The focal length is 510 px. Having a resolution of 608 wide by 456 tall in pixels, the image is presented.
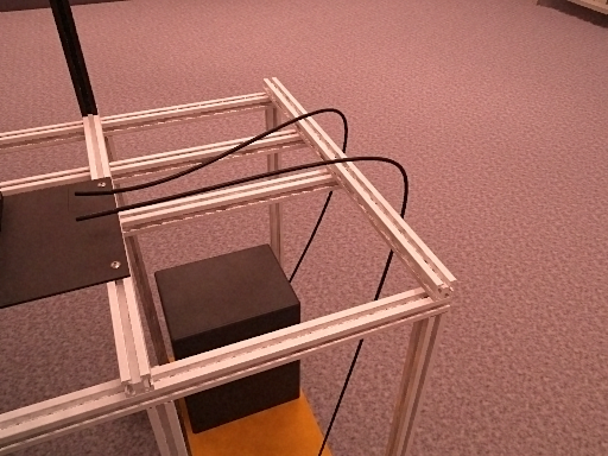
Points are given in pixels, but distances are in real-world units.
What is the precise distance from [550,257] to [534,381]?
0.443 m

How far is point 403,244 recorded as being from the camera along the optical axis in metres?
0.472

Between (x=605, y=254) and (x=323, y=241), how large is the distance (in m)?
0.785

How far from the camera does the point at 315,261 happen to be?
1401 mm

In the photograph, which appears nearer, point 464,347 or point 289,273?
point 464,347

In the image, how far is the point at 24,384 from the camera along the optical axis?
1.093 meters

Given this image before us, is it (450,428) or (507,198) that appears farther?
(507,198)

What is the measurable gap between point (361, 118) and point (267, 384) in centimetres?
139.9

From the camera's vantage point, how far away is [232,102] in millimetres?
745

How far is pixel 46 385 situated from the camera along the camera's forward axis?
1.092 meters

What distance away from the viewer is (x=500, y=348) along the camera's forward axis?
1.179 meters

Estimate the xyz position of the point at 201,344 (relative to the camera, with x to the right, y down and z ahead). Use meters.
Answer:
(-0.155, 0.177, 0.778)

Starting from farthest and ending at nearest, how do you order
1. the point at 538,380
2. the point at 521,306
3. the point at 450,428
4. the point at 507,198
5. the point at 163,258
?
the point at 507,198 → the point at 163,258 → the point at 521,306 → the point at 538,380 → the point at 450,428

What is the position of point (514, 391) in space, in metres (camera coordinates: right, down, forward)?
(0.447, 0.346, 1.091)

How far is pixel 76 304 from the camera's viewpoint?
1271 millimetres

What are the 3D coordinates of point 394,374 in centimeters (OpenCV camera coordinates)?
(19.8, 31.9, 112.1)

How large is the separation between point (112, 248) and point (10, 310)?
98.2 centimetres

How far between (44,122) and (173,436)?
1.926 meters

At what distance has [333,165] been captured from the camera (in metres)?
0.584

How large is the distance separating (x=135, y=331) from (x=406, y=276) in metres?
1.052

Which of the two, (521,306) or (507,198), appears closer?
(521,306)

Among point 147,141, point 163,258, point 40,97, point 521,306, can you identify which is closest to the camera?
point 521,306

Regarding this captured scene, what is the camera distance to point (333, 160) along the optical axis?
0.500 m
